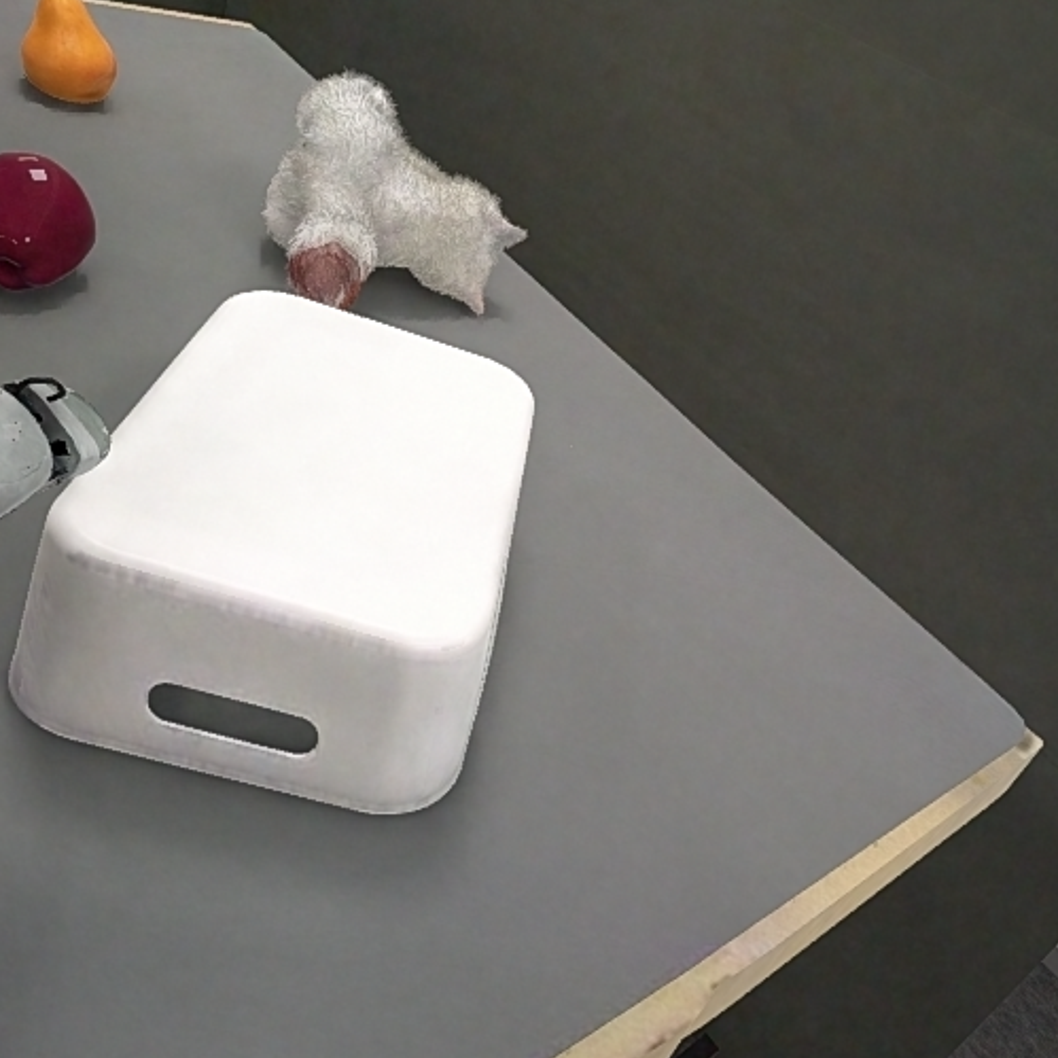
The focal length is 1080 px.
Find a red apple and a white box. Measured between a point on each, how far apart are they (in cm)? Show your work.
Red apple: pixel (26, 249), depth ≈ 66.6 cm
White box: pixel (293, 425), depth ≈ 52.6 cm
Gap in the image plane ≈ 24.3 cm
Depth gap = 66.6 - 52.6 = 14.0 cm
Distance = sqrt(gap in the image plane^2 + depth gap^2) = sqrt(24.3^2 + 14.0^2) = 28.0 cm
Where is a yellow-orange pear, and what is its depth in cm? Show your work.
Location: (79, 75)
Opposite edges: (23, 66), (95, 23)
Apparent size = sqrt((95 - 23)^2 + (66 - 23)^2) = 84 px
Physical size ≈ 7.1 cm
Distance from the camera = focal length * physical size / apparent size = 1080 * 7.1 / 84 = 91.3 cm
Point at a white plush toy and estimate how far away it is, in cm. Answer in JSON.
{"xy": [367, 168], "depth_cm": 80.0}
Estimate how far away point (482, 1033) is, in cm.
42.0
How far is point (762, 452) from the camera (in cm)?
108.0
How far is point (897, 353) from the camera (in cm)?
95.7
